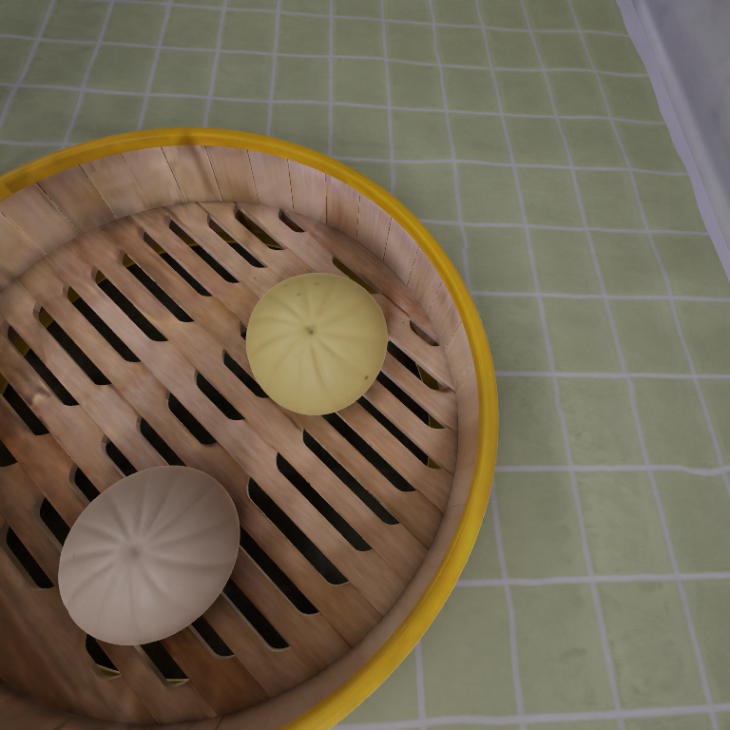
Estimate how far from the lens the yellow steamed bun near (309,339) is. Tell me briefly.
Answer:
Approximately 0.144 meters.
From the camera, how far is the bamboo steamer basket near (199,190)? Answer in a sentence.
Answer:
I'd say 0.202 meters.
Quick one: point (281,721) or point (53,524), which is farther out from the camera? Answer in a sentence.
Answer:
Point (53,524) is deeper.
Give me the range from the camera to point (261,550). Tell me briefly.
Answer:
Estimated at 0.177 meters.
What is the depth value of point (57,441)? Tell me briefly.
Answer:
Looks like 0.161 meters.
